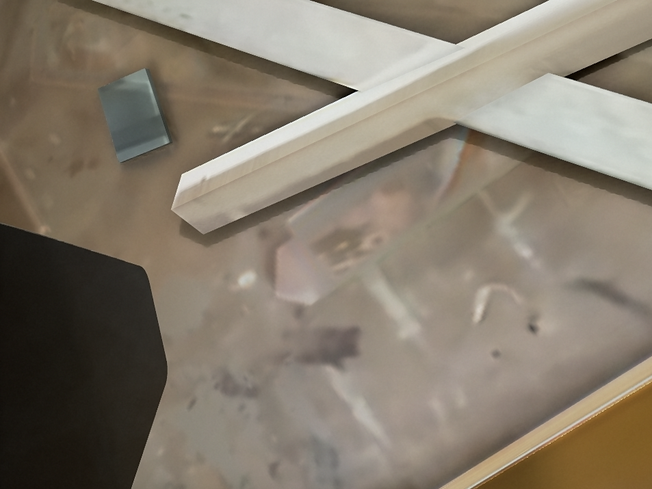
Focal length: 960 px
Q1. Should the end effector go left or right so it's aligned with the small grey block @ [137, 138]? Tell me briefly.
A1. For the small grey block @ [137, 138], it's left.

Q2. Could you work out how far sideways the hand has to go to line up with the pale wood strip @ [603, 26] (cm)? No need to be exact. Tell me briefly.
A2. Close to 5 centimeters right.

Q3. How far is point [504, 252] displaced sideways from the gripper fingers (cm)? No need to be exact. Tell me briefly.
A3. That's 2 centimeters right.

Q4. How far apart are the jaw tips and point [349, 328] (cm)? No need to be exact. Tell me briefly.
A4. The gap is 23 centimeters.

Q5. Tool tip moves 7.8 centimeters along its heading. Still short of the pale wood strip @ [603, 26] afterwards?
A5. Yep

